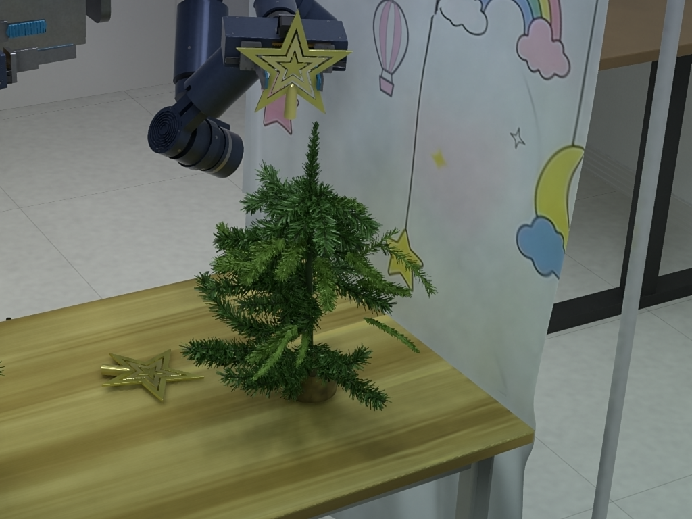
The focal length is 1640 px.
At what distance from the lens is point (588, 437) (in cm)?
359.0

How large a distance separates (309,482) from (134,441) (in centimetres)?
24.5

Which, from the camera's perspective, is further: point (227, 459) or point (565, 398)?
point (565, 398)

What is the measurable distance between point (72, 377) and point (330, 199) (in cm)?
47.0

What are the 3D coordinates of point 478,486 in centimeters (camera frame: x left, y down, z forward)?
(-18.3, 31.4, 227.8)

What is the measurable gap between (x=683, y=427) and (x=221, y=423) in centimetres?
169.6

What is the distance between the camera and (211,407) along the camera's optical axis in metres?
2.26

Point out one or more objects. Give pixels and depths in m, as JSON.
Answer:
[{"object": "gold star ornament", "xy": [291, 89], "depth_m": 2.065}]

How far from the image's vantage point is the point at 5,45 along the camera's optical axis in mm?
2339

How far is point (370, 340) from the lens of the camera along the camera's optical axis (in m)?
2.44

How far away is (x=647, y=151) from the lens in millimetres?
1991

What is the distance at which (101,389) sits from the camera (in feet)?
7.50

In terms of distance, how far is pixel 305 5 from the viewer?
2.31 m

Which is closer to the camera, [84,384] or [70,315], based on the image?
[84,384]

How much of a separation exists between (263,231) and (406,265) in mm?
193

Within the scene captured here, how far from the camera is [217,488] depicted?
6.866 feet

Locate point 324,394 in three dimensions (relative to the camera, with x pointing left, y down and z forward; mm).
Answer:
(30, 187, 2279)

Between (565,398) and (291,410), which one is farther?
(565,398)
